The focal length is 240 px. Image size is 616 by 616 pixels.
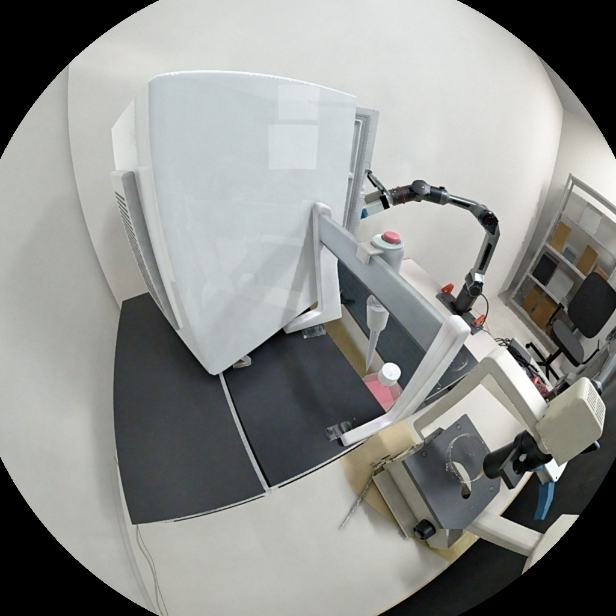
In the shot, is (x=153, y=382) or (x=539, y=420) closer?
(x=539, y=420)

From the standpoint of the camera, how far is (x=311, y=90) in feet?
0.712

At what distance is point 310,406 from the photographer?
40.0cm

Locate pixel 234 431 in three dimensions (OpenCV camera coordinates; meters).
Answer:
(-0.126, 0.212, 0.352)

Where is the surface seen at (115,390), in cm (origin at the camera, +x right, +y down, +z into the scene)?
(-40.8, 17.5, 36.0)

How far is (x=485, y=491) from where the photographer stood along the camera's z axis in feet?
0.793

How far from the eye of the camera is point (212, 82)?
0.136m

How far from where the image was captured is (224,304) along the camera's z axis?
31.2 centimetres

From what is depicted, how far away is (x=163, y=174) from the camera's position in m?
0.164

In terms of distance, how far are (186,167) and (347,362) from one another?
0.433 metres

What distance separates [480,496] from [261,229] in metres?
0.571

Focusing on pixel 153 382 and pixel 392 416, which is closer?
pixel 392 416

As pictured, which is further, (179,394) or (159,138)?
(179,394)

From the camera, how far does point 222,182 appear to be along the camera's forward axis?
0.709 ft

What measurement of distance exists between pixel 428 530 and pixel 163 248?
0.646 metres

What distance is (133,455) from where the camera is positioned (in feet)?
0.915

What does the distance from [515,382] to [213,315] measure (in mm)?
397
